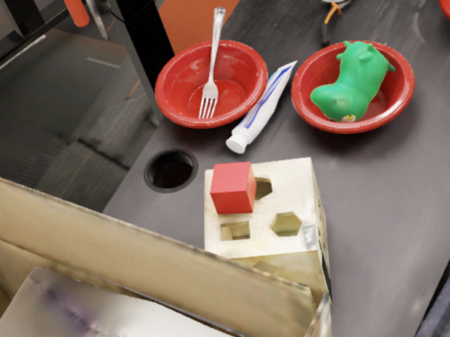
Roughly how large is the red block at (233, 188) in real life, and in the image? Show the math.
Real span ≈ 6.6 cm
Opposite edges: (233, 162), (233, 213)
Apparent span = 213 − 162 = 51 px
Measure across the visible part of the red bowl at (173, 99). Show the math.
Real span ≈ 17.6 cm
Opposite edges: (156, 102), (266, 65)
Apparent span = √((266 − 156)² + (102 − 65)²) = 116 px
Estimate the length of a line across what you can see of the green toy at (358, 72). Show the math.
Real span ≈ 12.0 cm
Opposite edges: (327, 117), (375, 48)
Apparent span = √((375 − 327)² + (117 − 48)²) = 84 px
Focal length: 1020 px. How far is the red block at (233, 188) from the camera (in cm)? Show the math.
Distance = focal length × real span / apparent span = 1020 × 6.6 / 51 = 132.0 cm
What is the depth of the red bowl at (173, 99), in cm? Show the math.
Distance = focal length × real span / apparent span = 1020 × 17.6 / 116 = 154.8 cm
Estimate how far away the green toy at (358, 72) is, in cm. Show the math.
Distance = focal length × real span / apparent span = 1020 × 12.0 / 84 = 145.7 cm
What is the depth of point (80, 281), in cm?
114.5
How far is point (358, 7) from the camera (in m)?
1.65
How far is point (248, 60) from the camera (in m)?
1.59
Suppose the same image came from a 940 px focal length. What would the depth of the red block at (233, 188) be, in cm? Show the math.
Distance = focal length × real span / apparent span = 940 × 6.6 / 51 = 121.6 cm
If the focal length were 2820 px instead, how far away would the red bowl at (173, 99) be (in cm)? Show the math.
Distance = focal length × real span / apparent span = 2820 × 17.6 / 116 = 427.9 cm
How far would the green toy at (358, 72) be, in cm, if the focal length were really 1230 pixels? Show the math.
Distance = focal length × real span / apparent span = 1230 × 12.0 / 84 = 175.7 cm
